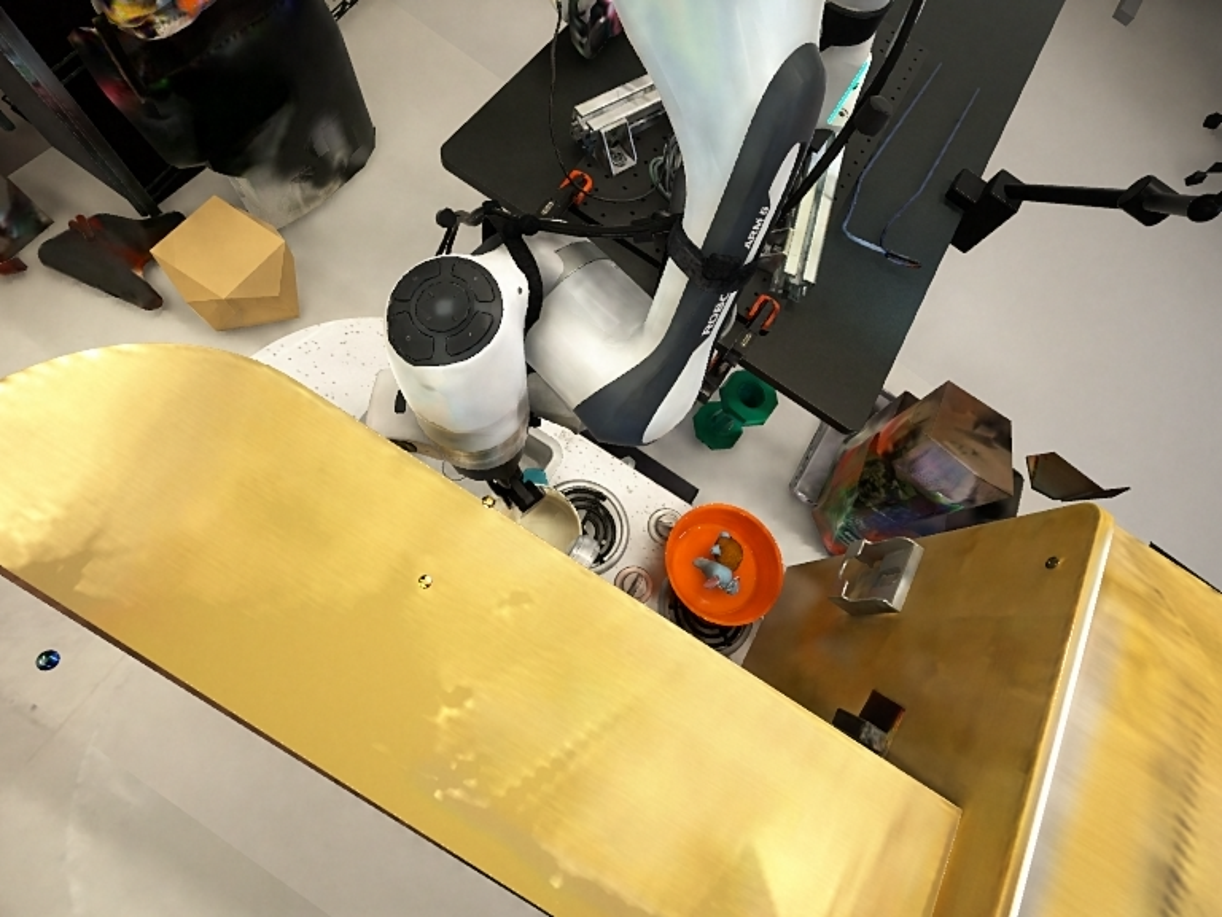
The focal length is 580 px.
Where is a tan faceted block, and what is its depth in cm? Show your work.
Pixel: (237, 280)
Opposite edges: (193, 310), (280, 235)
Size in the image = √((280 - 193)² + (310 - 235)²) = 115 px
Actual size ≈ 24.2 cm
Depth = focal length × actual size / size in the image = 580 × 24.2 / 115 = 122.1 cm
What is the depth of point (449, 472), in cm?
84.7
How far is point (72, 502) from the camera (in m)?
0.313
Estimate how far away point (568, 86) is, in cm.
75.0
